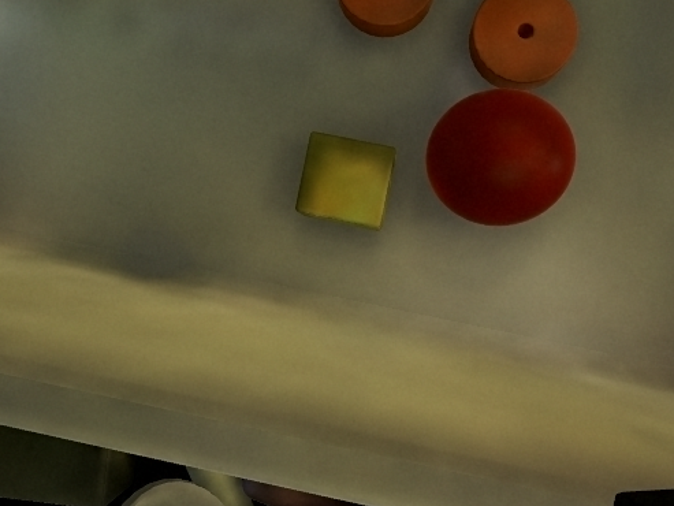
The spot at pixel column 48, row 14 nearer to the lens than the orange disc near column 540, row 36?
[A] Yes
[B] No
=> B
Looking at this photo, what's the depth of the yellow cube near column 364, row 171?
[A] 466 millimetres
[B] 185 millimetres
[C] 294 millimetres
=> B
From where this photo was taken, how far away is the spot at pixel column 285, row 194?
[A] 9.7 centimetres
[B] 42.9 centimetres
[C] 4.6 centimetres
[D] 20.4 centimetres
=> D
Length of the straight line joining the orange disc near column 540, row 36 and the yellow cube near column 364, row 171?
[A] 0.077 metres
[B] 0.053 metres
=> A
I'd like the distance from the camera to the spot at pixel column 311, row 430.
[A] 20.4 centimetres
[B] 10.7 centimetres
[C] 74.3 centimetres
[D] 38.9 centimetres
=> B
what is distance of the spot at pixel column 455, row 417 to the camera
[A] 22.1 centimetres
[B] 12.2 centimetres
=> B
